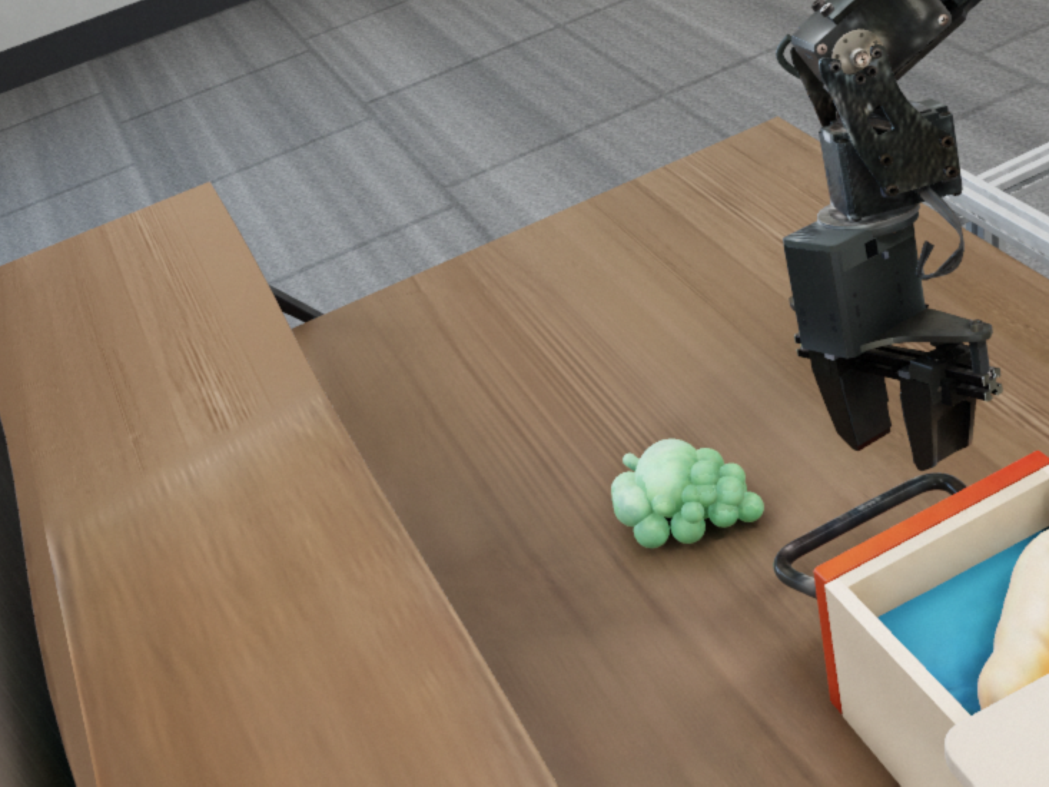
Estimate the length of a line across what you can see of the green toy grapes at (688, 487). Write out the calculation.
True size ≈ 7.0 cm
Opposite edges: (615, 513), (742, 468)
Apparent size = sqrt((742 - 615)^2 + (513 - 468)^2) = 135 px
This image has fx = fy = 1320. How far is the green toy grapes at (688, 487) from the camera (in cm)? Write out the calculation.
Distance = focal length * true size / apparent size = 1320 * 7.0 / 135 = 68.4 cm
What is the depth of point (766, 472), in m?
0.719
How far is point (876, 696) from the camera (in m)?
0.535
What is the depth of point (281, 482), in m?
0.598
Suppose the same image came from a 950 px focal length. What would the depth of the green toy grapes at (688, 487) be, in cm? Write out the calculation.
Distance = focal length * true size / apparent size = 950 * 7.0 / 135 = 49.3 cm
